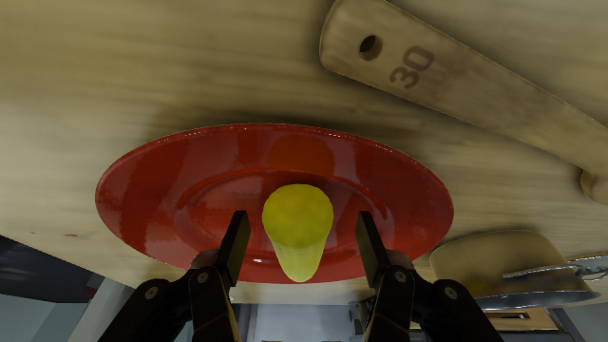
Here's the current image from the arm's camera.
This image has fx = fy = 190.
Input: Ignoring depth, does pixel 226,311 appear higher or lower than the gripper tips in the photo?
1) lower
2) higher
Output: 1
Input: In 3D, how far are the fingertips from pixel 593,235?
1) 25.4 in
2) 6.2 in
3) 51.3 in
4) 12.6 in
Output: 4
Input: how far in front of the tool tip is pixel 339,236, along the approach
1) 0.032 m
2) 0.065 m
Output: 1
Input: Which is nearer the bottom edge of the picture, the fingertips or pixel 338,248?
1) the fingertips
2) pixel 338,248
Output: 2
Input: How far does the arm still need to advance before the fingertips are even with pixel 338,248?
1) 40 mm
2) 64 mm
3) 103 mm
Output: 1
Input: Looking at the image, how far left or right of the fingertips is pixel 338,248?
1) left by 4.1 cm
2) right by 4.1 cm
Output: 2
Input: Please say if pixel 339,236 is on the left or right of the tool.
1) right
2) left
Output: 1
